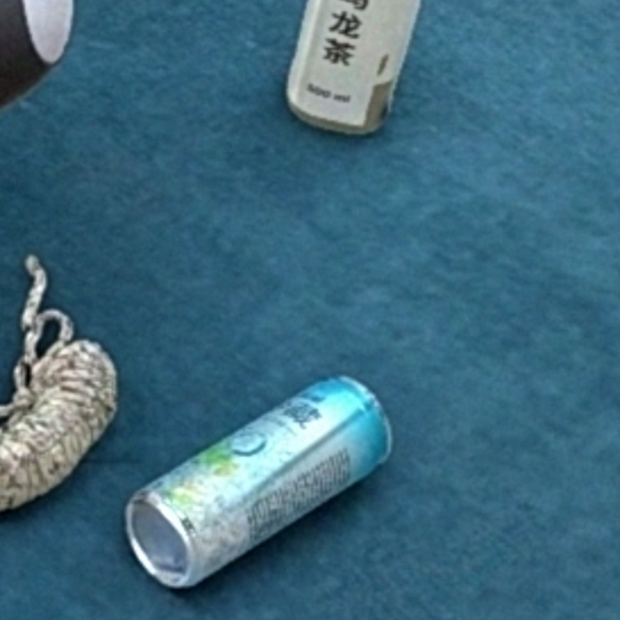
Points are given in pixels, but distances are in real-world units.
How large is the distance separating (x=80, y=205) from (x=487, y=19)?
33.0 cm

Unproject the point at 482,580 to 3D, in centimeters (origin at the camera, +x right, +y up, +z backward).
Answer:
(9.3, -14.6, -165.7)

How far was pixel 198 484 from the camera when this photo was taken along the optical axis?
62.64 inches

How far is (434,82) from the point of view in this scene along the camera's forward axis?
1.924 m

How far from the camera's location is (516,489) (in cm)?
170.7

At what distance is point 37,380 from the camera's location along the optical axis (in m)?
1.665

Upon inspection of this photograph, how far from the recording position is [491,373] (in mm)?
1763

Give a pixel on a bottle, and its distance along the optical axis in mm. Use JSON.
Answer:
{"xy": [380, 10], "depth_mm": 1800}

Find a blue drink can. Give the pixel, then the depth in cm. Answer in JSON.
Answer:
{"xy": [344, 450], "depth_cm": 163.9}

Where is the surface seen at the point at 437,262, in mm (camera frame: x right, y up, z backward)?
(75, 28, -1816)

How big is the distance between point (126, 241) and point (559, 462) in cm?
28.1

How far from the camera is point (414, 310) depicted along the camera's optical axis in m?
1.786

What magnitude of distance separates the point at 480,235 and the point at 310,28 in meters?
0.159

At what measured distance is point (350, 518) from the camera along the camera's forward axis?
1669mm

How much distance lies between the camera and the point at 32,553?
63.47 inches
